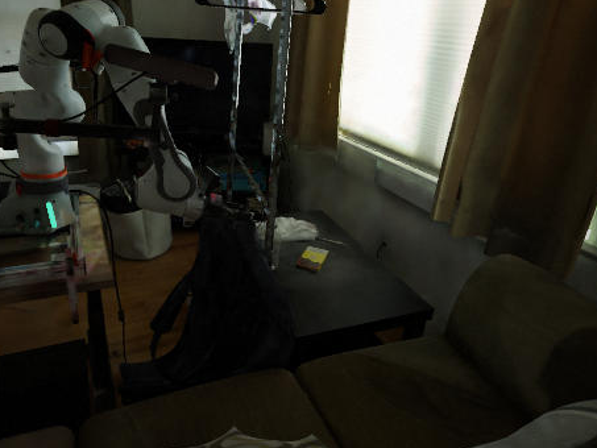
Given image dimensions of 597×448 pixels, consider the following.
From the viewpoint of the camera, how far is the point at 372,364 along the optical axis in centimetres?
134.8

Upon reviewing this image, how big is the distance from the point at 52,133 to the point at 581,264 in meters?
1.571

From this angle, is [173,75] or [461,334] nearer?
[173,75]

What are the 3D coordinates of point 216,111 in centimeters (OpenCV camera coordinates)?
(-54.8, -75.5, 285.5)

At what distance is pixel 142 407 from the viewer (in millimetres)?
1118

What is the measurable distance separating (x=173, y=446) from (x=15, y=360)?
3.311 feet

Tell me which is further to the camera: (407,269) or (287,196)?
(287,196)

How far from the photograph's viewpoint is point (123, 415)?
3.593 feet

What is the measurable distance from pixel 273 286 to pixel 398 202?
1149mm

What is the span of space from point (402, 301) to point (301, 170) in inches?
61.26

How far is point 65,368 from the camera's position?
64.76 inches

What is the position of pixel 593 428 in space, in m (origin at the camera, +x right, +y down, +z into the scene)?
(0.580, 0.399, 0.940)

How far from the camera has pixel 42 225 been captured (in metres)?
1.237

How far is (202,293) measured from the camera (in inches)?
61.12

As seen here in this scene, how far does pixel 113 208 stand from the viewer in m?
2.420

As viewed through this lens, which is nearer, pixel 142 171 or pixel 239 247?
pixel 239 247

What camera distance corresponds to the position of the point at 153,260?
262.9cm
